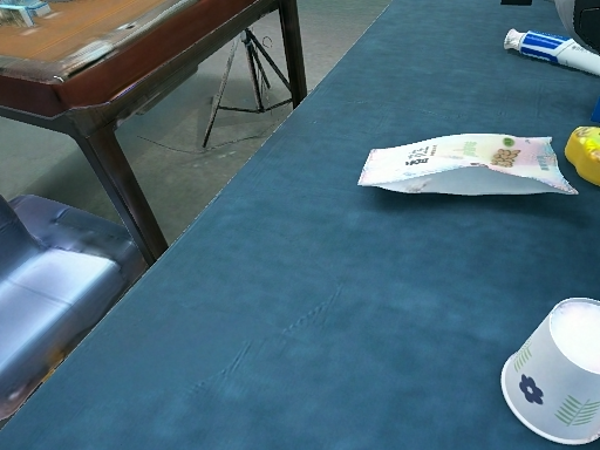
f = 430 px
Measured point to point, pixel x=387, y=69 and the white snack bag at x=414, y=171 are 33.0 centimetres apart.
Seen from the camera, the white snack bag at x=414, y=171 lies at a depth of 45.7 centimetres.
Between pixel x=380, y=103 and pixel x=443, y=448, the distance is 48.1 centimetres.
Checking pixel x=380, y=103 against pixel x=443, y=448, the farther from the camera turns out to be pixel x=380, y=103.
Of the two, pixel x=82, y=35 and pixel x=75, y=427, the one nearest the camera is pixel x=75, y=427.
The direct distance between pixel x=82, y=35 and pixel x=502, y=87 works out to 92.1 centimetres.
